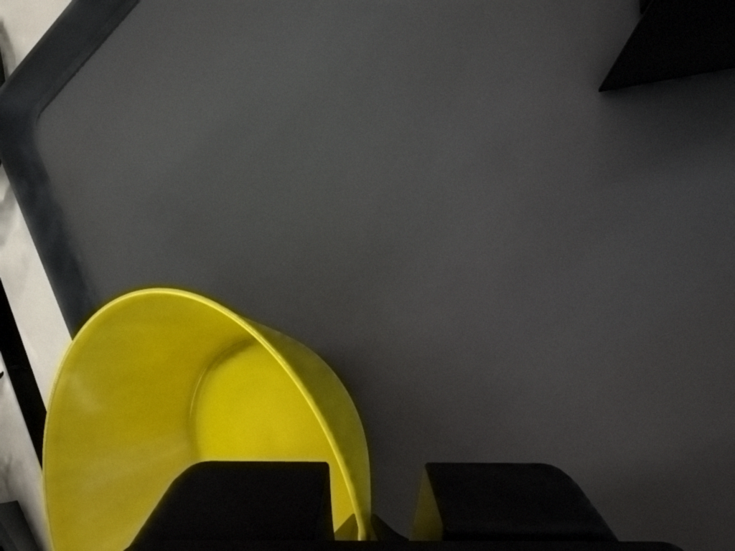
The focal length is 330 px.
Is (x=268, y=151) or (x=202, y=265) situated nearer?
(x=268, y=151)

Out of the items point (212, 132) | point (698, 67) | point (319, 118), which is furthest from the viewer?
point (212, 132)

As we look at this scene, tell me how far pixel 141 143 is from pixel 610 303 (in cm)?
34.3

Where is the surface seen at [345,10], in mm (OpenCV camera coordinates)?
(-14, -164, 204)

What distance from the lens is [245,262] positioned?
23.8 centimetres

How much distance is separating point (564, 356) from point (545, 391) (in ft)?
0.070

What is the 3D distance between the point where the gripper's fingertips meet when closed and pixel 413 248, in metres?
0.136

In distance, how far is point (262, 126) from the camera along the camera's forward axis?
0.747 ft

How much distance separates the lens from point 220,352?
7.77 inches

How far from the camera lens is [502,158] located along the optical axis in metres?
0.179

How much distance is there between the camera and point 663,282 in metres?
0.158

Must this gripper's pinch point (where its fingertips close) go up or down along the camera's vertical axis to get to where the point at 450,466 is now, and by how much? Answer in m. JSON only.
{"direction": "up", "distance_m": 0.075}

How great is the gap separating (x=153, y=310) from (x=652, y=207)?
23.8 centimetres

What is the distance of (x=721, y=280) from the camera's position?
0.151m

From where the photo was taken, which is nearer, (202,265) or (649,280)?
(649,280)

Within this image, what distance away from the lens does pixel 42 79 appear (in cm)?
28.8

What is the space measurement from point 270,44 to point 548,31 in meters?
0.169

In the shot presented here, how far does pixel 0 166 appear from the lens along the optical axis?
0.319m

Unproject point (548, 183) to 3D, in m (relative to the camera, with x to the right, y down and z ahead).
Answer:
(0.094, -0.048, 0.172)

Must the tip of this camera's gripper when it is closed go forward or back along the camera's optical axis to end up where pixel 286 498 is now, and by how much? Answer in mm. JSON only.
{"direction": "back", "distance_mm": 94}

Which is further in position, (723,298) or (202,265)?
(202,265)

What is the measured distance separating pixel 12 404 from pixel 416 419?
0.402 m

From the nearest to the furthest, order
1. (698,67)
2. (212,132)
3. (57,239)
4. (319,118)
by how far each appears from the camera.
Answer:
(698,67)
(319,118)
(212,132)
(57,239)

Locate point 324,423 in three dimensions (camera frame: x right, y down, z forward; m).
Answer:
(-0.013, 0.044, 0.097)

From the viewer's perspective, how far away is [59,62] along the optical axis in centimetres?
28.1

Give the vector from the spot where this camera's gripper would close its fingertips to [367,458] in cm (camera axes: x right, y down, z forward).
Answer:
(0.2, -2.2, 0.8)

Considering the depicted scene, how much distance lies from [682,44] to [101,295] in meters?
0.408
